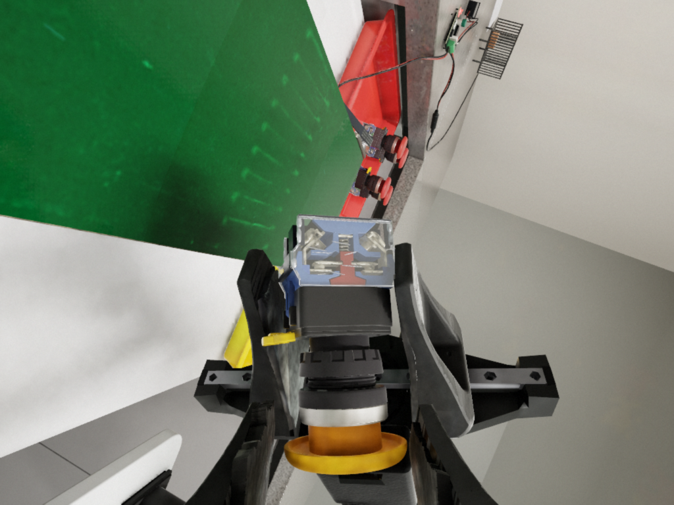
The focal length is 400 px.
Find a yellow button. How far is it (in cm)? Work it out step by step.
Position in the image: (326, 261)
Endpoints: (323, 215), (339, 474)
Size in the image = √((339 - 323)² + (474 - 215)²) = 259 px
Physical size ≈ 7.3 cm
Distance = focal length · physical size / size in the image = 400 · 7.3 / 259 = 11.3 cm
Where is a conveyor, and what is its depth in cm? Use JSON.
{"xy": [362, 143], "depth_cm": 45.5}
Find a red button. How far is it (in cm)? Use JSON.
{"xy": [379, 133], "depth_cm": 64.6}
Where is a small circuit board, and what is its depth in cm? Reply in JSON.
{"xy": [449, 38], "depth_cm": 49.7}
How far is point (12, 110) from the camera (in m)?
0.103
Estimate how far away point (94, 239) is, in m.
0.234
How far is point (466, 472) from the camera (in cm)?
10.1
